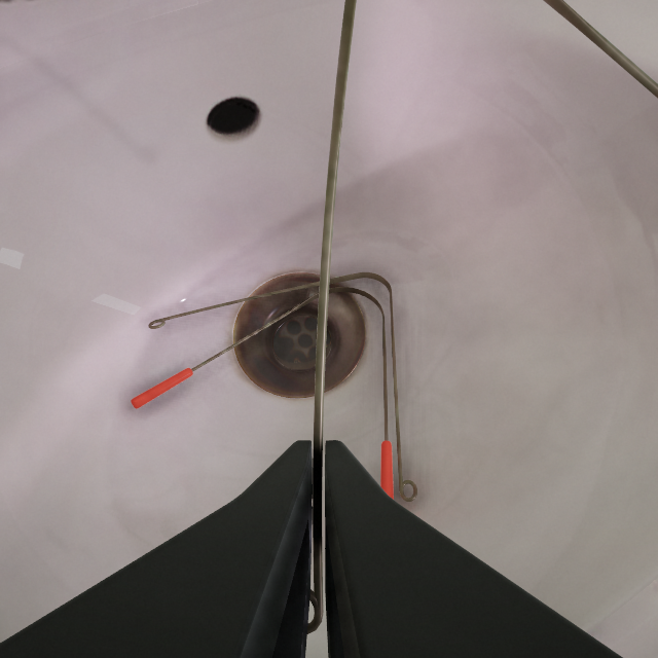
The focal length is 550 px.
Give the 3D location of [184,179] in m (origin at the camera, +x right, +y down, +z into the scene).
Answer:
(-0.069, -0.072, 0.266)

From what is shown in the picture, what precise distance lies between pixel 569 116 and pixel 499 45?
0.04m

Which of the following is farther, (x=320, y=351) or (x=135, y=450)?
(x=135, y=450)

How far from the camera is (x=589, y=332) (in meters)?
0.23

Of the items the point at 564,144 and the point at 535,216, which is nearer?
the point at 564,144

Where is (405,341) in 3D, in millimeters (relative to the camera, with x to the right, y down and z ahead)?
(42, 7, 308)

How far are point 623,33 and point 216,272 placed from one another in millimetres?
223

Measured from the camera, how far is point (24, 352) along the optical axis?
0.24 meters

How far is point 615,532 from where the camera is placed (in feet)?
0.59

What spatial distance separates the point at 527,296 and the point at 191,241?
0.574ft

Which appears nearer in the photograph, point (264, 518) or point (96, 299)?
point (264, 518)

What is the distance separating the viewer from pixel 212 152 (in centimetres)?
26.0

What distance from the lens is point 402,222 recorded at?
31.2 centimetres

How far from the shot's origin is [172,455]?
27.4cm

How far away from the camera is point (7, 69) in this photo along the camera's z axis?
0.658ft

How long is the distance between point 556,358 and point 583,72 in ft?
0.40

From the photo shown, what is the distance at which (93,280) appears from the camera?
26.9cm
